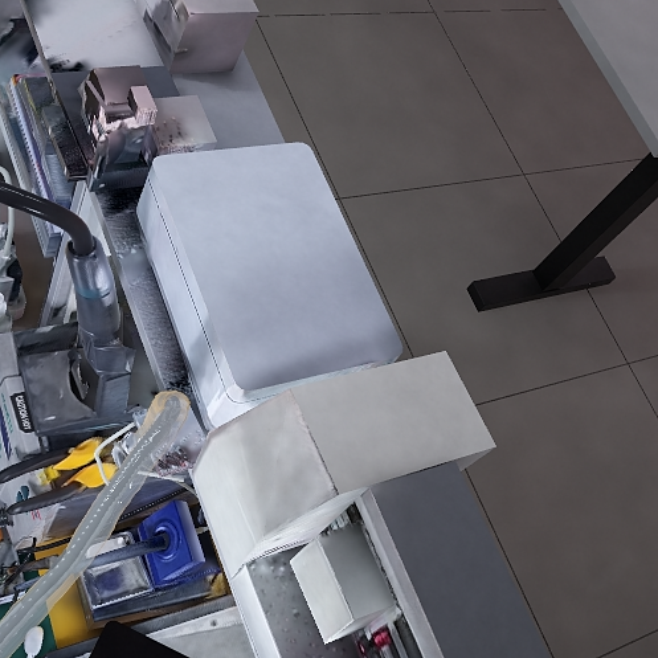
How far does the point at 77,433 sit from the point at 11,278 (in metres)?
0.219

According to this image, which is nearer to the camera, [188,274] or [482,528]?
[482,528]

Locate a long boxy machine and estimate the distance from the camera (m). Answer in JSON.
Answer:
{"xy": [299, 519], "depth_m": 0.653}

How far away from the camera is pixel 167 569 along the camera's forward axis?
1.000m

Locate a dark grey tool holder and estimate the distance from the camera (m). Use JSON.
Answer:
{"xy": [53, 392], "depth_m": 0.969}

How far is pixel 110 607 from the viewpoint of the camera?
100.3cm

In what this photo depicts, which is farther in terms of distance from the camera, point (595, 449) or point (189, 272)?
point (595, 449)

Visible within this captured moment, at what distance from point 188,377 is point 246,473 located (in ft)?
0.522

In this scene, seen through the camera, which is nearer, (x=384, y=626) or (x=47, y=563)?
(x=384, y=626)

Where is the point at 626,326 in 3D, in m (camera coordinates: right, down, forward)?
(0.780, -0.007, 2.601)

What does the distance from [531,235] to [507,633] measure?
2.106m

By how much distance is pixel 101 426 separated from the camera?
0.984 metres

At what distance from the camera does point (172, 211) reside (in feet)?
2.599

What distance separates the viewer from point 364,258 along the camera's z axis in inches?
94.00

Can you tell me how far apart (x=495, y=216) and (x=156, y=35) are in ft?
5.784

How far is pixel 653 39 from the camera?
196.9 centimetres

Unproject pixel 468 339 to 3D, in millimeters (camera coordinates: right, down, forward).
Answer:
(333, 25, 2382)

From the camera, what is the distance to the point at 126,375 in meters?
0.910

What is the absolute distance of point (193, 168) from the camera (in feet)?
2.701
